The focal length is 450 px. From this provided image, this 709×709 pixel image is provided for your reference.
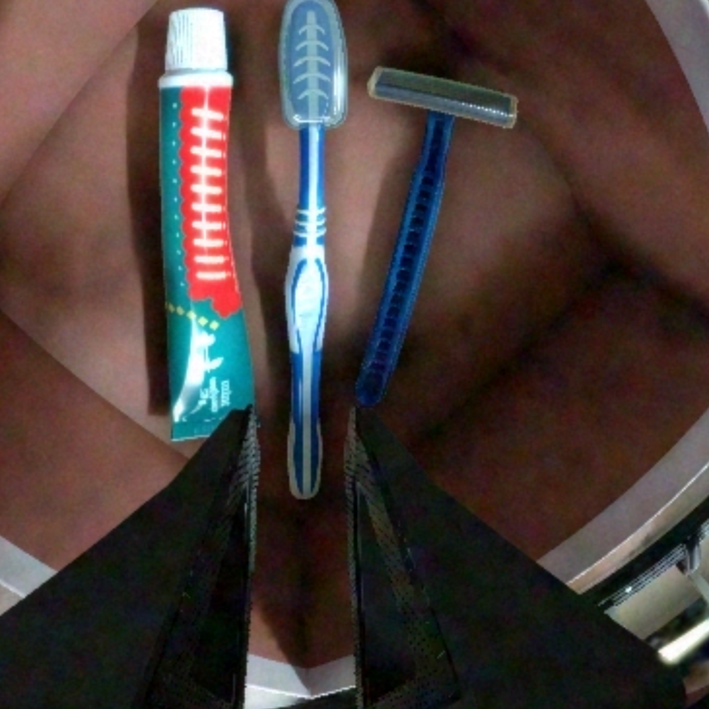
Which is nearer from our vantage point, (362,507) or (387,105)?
(362,507)

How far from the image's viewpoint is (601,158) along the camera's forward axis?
4.31 inches

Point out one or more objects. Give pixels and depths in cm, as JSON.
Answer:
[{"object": "blue razor", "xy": [408, 249], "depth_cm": 14.1}]

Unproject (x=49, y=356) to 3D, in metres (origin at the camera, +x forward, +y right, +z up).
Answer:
(0.143, -0.115, -0.007)

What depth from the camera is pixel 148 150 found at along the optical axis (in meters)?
0.114

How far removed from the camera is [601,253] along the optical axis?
16.3cm

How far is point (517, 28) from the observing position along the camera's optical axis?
0.282 feet

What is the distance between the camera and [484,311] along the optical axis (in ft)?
0.542

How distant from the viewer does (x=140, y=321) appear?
0.470ft

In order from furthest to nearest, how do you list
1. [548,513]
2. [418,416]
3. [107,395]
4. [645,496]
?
[418,416]
[107,395]
[548,513]
[645,496]

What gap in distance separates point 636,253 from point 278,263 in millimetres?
128

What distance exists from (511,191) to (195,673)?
161 mm

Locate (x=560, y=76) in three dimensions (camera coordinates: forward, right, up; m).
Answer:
(0.091, 0.057, 0.067)

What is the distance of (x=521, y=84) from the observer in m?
0.111

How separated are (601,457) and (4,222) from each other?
21.4 cm

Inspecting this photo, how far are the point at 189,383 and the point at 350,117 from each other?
10.1 cm

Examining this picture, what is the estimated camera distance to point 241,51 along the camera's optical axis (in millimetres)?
104

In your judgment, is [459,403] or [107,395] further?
[459,403]
